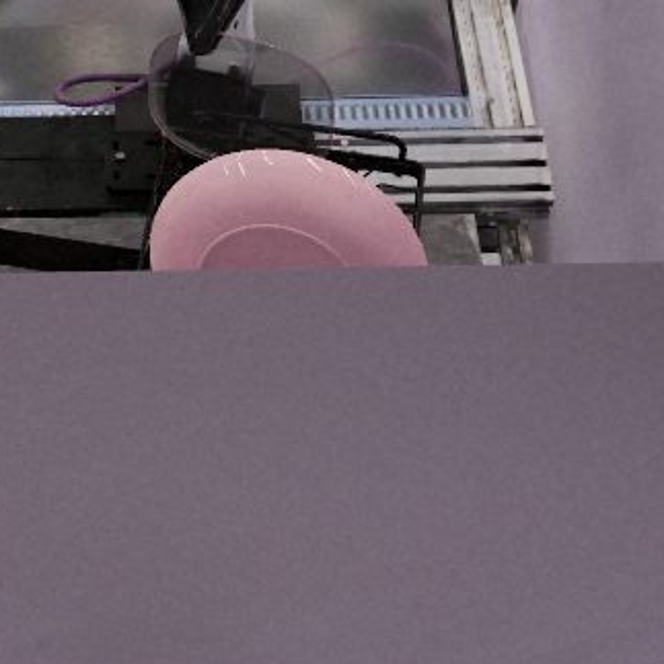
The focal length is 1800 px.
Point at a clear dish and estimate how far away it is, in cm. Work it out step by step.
Position in the image: (241, 99)
Endpoints: (148, 95), (333, 95)
Size in the image = 333 - 148 = 185 px
Physical size: about 14.0 cm
Distance from the camera = focal length * physical size / size in the image = 1800 * 14.0 / 185 = 136.2 cm
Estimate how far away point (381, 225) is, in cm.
119.4
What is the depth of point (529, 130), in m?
1.738
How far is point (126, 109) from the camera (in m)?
1.744
